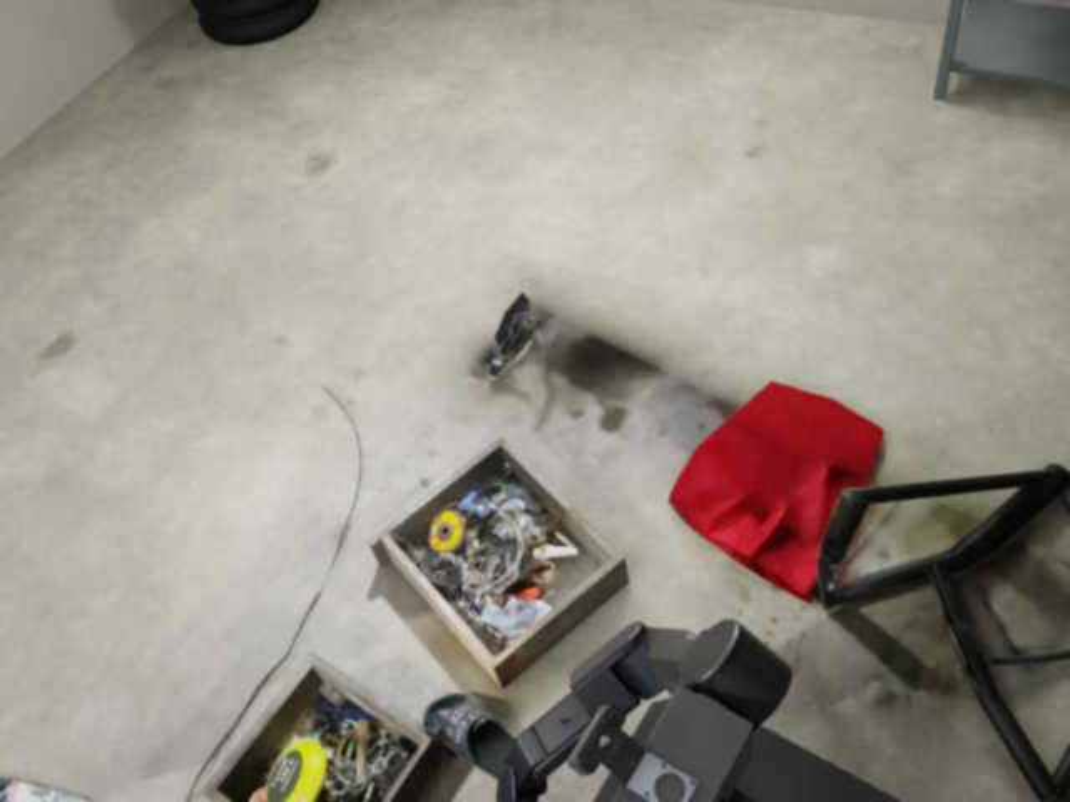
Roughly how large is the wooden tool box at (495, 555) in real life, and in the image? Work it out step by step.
Physical size: about 47.7 cm
Opposite edges: (430, 491), (571, 630)
Apparent size = sqrt((571 - 430)^2 + (630 - 491)^2) = 198 px
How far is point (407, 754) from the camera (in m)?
2.031
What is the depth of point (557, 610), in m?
2.124
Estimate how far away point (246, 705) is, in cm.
221.1
